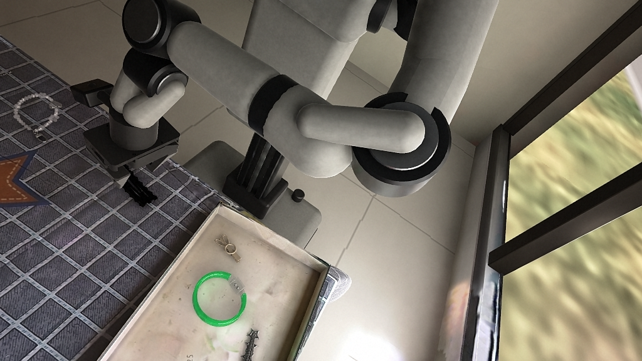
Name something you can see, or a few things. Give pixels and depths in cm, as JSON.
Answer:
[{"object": "clear bead strand", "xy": [52, 105], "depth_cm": 60.0}, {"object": "star hair clip", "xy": [252, 346], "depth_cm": 49.8}, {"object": "green plastic bangle", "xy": [234, 286], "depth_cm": 52.8}]

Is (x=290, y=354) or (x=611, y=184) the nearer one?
(x=290, y=354)

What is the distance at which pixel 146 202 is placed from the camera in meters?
0.562

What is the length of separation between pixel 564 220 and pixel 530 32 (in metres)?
1.139

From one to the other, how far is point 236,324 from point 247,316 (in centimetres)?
2.0

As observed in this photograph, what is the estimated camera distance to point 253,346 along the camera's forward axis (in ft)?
1.645

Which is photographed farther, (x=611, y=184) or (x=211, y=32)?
(x=611, y=184)

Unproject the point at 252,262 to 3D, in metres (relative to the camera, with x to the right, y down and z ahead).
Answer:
(-0.111, 0.133, 0.577)

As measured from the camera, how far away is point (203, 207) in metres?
0.606

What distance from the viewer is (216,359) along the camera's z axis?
477mm

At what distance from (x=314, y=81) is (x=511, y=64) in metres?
1.745

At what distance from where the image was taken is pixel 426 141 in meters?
0.308

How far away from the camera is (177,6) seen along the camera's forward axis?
1.222 feet

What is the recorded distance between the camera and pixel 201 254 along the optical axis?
552mm

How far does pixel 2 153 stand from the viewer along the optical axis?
528 millimetres

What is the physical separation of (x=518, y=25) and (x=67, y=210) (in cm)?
204.9

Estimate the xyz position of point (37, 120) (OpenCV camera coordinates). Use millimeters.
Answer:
(-461, -97, 581)

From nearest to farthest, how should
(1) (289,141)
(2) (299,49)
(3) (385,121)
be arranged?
1. (3) (385,121)
2. (1) (289,141)
3. (2) (299,49)
